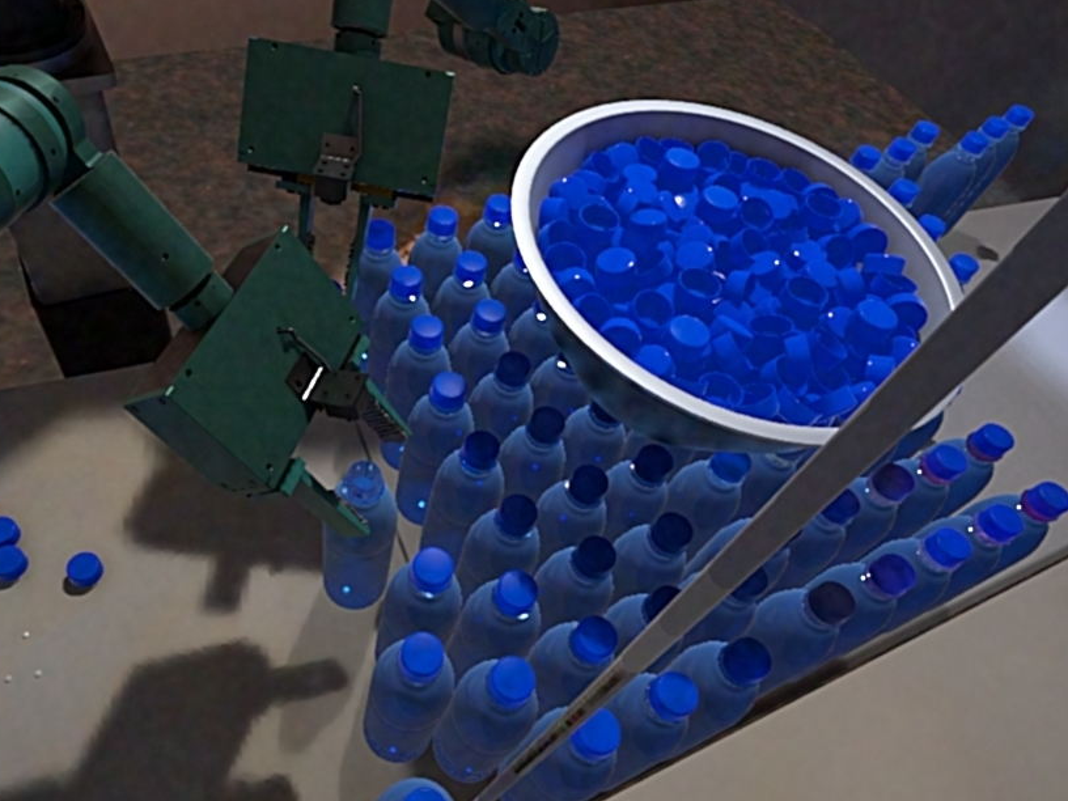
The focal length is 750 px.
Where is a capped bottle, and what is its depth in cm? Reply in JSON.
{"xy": [397, 712], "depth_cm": 49.5}
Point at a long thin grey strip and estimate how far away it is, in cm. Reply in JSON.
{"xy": [903, 405], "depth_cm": 12.3}
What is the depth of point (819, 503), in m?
0.149
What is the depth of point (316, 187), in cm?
53.7
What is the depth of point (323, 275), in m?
0.507
